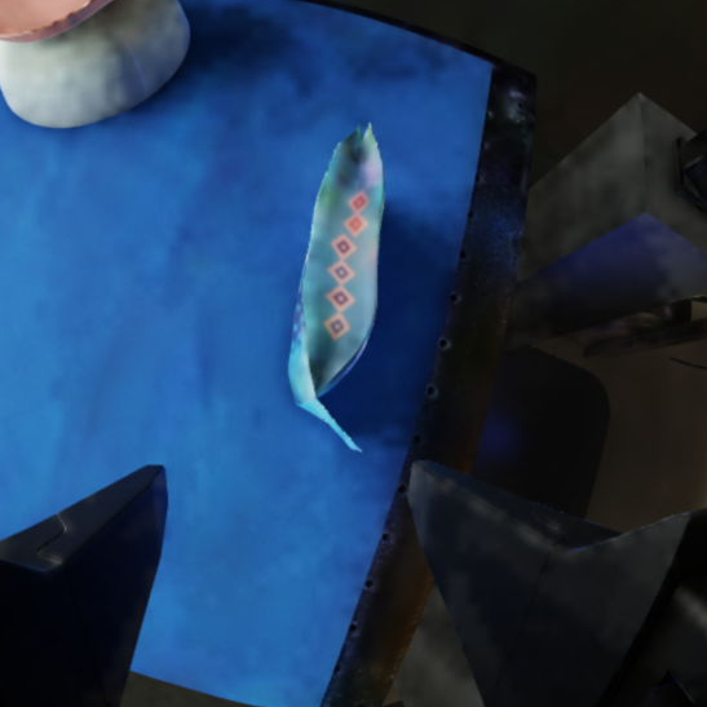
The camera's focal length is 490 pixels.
[request] Please compute the straight-line distance between the blue packet at pixel (332,275) and the pink dish at pixel (23,4). Reply in plain English.
[reply] The segment joining the blue packet at pixel (332,275) and the pink dish at pixel (23,4) has a length of 0.259 m.
[request] Which is further off, the point at (58,179) or the blue packet at pixel (332,275)? Reply in plain English.
[reply] Comparing how far the point at (58,179) and the blue packet at pixel (332,275) are from the camera, the farther is the point at (58,179).
[request] farther from camera: the point at (520,597) or the pink dish at pixel (23,4)? Reply in plain English.
[reply] Between the point at (520,597) and the pink dish at pixel (23,4), the greater distance from the camera belongs to the pink dish at pixel (23,4).
